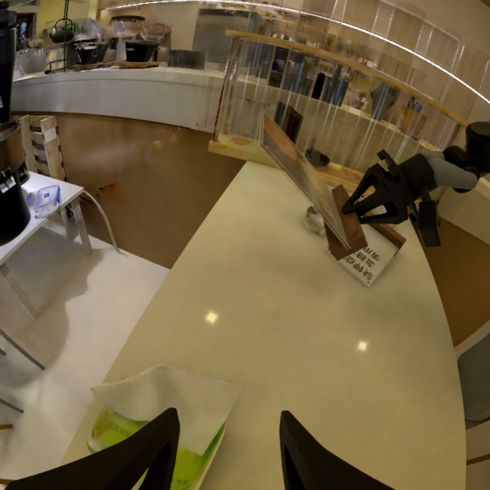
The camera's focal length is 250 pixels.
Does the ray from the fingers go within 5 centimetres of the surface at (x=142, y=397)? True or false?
false

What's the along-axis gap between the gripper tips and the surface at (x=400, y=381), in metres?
about 0.206 metres

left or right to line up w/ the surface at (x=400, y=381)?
right

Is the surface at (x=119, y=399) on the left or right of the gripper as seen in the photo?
left

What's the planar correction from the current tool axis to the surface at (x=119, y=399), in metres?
left 0.095 metres / down 0.061 metres

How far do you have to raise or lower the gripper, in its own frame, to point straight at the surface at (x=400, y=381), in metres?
down 0.180 metres

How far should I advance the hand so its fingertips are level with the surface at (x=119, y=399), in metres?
about 0.065 metres

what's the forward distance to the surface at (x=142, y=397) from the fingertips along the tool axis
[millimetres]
about 71 millimetres

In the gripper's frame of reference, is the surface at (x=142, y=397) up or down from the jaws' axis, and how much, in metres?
down 0.060 metres

